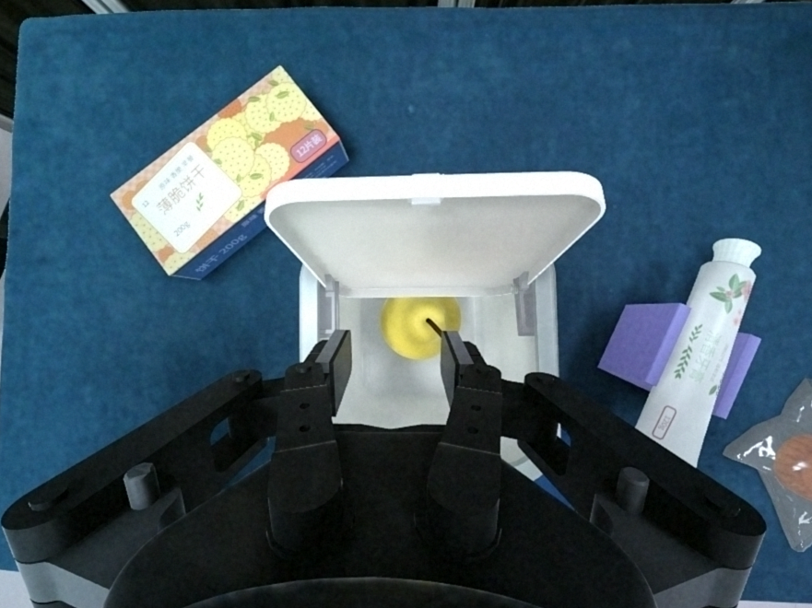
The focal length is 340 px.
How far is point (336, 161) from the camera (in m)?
0.345
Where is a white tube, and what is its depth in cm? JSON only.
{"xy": [707, 343], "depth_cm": 27.0}
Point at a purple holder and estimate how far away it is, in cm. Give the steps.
Pixel: (650, 324)
Edge pixels: (625, 380), (660, 304)
Span in the image = √((660 − 625)² + (380 − 304)²) = 84 px
True span ≈ 7.8 cm
Distance = focal length × true span / span in the image = 340 × 7.8 / 84 = 31.6 cm
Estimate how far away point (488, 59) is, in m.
0.360
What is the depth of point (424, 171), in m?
0.358
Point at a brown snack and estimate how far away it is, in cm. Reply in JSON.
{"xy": [805, 462], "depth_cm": 31.3}
